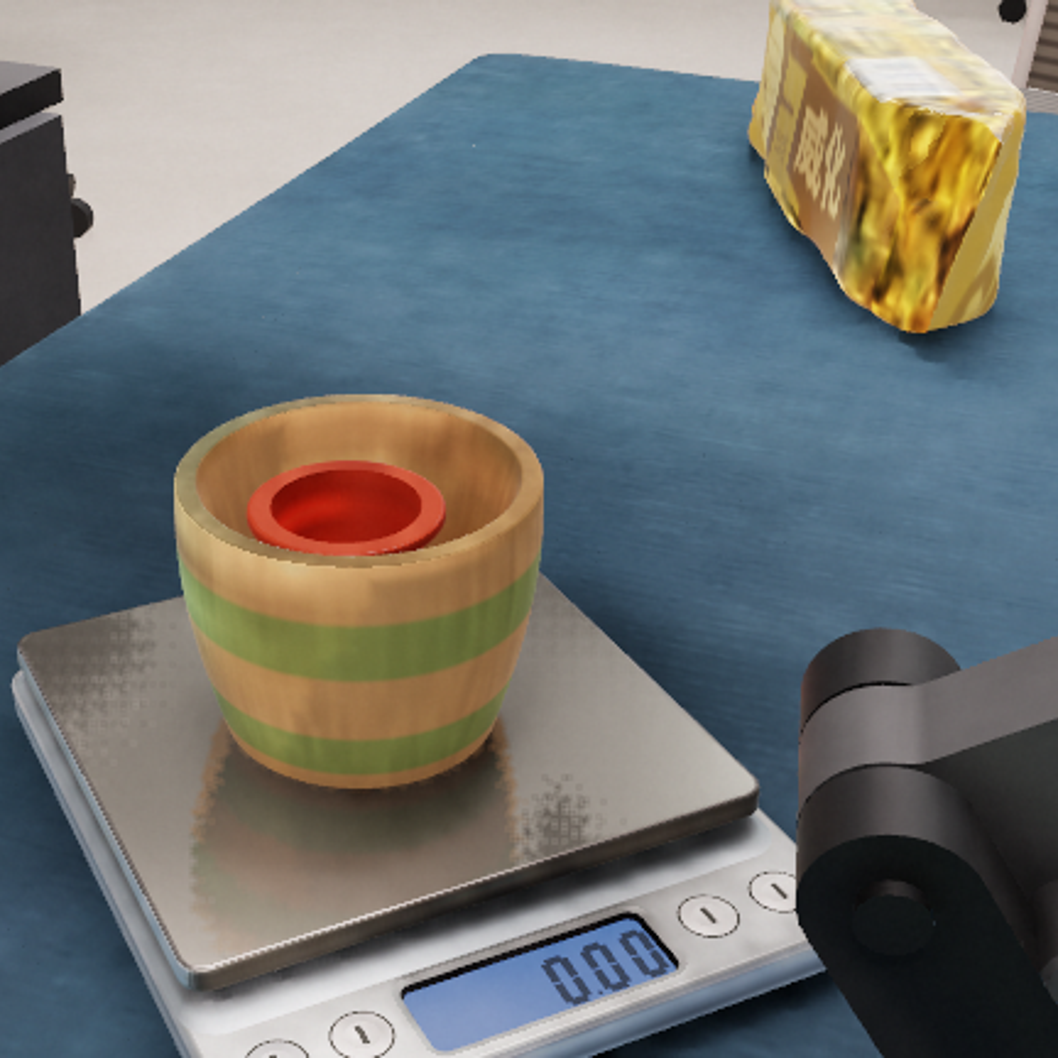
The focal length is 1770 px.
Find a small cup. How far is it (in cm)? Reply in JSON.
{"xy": [380, 672], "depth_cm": 26.6}
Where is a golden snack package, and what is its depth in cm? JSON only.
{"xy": [873, 116], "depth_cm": 47.3}
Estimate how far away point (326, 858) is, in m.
0.270
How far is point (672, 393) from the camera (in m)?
0.451
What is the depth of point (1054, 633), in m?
0.353
